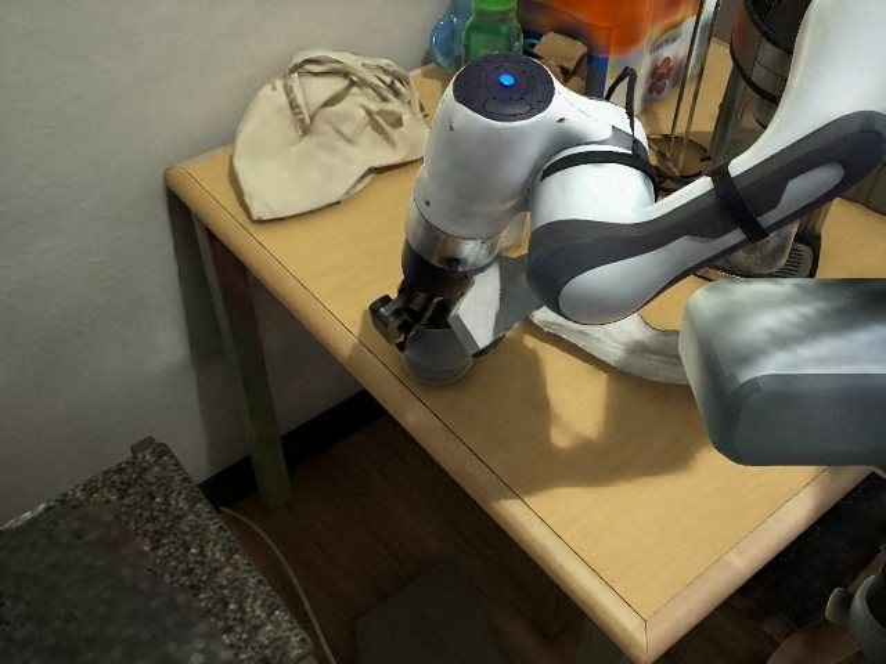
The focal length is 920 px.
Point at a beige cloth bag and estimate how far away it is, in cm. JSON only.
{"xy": [277, 162], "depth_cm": 118.3}
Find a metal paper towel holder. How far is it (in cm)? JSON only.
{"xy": [670, 141], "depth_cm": 126.1}
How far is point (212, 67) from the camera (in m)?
1.235
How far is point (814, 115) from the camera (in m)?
0.573
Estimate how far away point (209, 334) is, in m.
1.515
